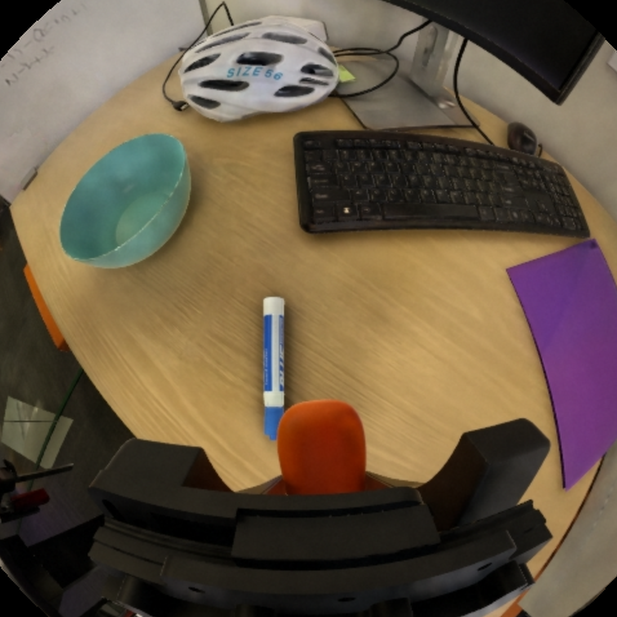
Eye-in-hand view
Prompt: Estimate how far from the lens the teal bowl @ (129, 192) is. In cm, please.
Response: approx. 29.2 cm

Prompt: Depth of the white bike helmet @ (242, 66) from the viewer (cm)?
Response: approx. 24.7 cm

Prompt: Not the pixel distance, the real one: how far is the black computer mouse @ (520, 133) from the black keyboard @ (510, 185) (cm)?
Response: approx. 15.0 cm

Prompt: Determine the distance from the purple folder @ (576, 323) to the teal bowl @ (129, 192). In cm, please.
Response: approx. 59.9 cm

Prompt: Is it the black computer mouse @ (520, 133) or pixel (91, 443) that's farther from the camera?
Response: pixel (91, 443)

